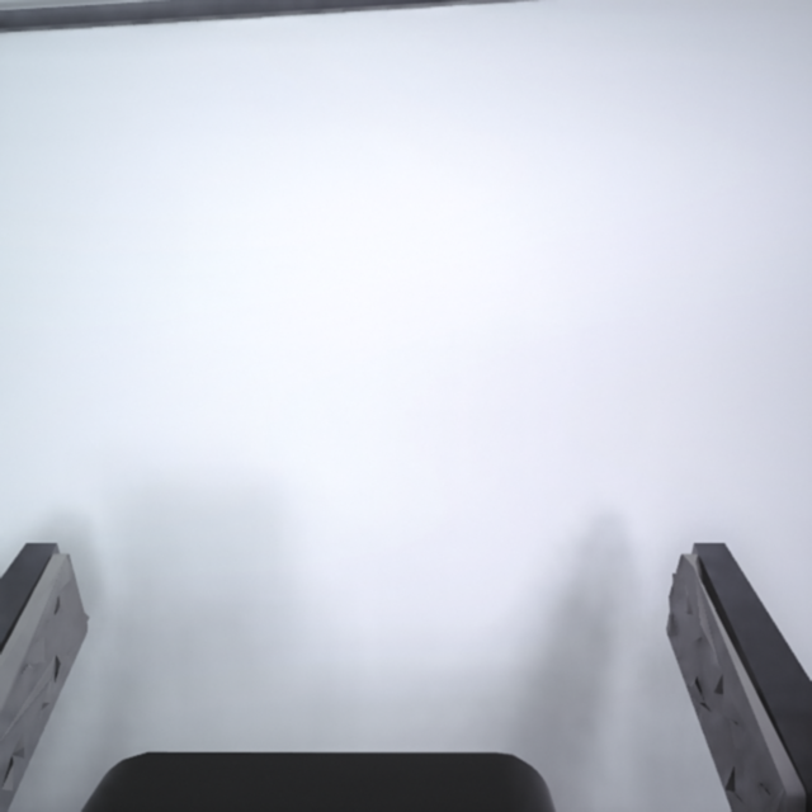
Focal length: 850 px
How much left-right adjustment before the fingers are lined up with pixel column 108, row 151? In m, please. No need to be exact. Return JSON. Positive means right. -> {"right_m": -0.05}
Give the straight-line distance between pixel column 150, row 457 and the tool tip. In m, please. No need to be exact. Return JSON. -> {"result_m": 0.05}
how far is pixel column 70, row 414 off the gripper centerline, left or right? In m, please. No need to be exact. Return JSON. Positive means right. -> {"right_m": -0.06}
How much does the wrist need to advance for the fingertips to be even with pixel column 70, row 414? In m, please. No need to be exact. Return JSON. -> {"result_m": 0.04}
